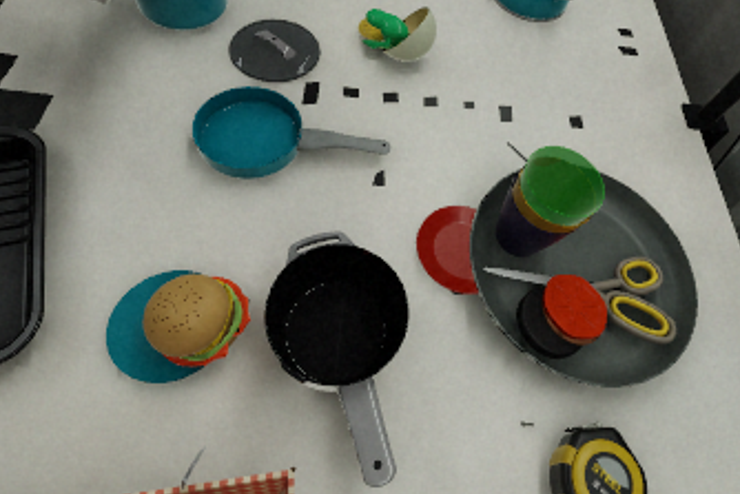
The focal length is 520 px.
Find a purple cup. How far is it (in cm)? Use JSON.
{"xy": [510, 240], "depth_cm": 52.2}
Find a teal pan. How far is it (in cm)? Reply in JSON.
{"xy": [255, 149], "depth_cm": 57.8}
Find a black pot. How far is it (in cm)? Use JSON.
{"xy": [344, 317], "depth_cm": 48.7}
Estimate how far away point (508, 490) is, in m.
0.441
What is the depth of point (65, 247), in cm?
48.7
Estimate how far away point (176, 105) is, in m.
0.595
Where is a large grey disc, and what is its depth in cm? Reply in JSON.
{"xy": [579, 255], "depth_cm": 56.9}
